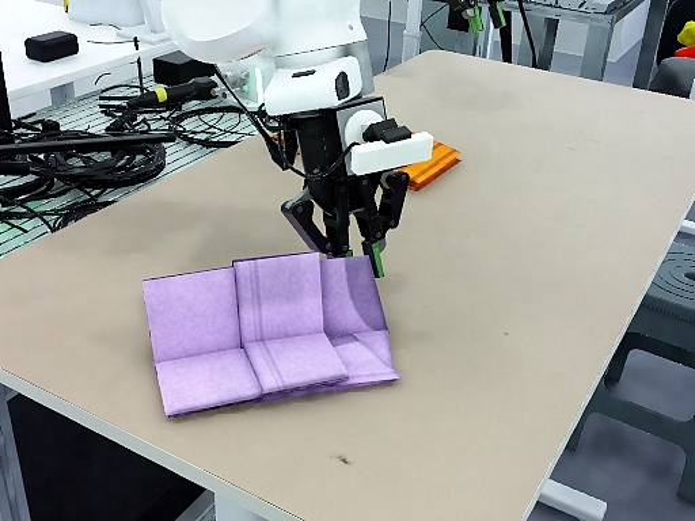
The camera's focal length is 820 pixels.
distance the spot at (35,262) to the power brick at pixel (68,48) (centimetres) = 95.3
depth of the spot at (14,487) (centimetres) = 103.3
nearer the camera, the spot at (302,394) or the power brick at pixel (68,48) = spot at (302,394)
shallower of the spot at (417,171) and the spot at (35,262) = spot at (35,262)
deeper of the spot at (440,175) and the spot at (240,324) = spot at (440,175)
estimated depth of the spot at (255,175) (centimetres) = 108.9
